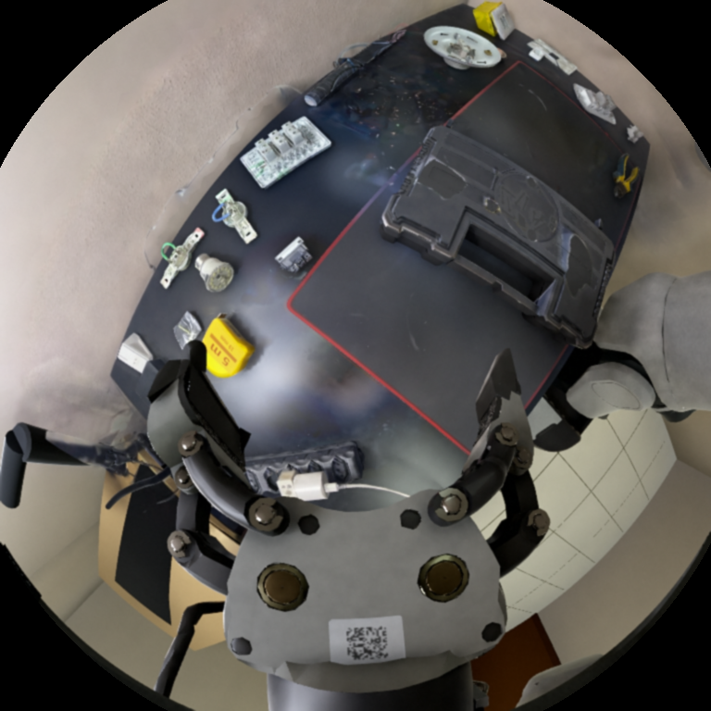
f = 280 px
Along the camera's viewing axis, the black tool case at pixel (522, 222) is 259 mm out.
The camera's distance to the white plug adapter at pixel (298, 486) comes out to 305 mm.
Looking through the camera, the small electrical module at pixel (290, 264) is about 323 mm away.
